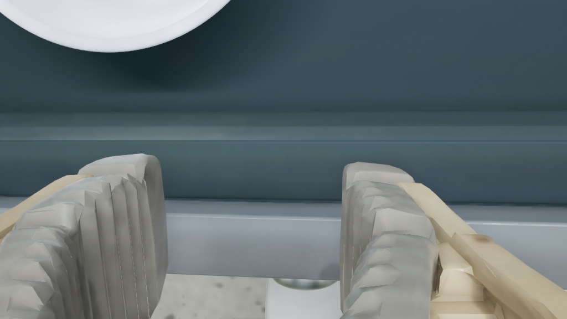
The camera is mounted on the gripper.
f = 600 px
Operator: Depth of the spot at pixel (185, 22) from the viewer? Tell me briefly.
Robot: The spot at pixel (185, 22) sits about 20.3 cm away.
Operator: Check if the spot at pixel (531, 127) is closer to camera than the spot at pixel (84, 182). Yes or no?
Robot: no
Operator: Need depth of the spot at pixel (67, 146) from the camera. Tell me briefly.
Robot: Its depth is about 18.7 cm.
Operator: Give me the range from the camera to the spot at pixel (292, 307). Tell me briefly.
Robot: It's roughly 64.7 cm from the lens.
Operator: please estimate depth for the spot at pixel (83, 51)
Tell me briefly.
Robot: I'd say 28.2 cm.
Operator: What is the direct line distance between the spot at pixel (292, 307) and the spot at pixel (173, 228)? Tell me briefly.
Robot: Approximately 49.7 cm.
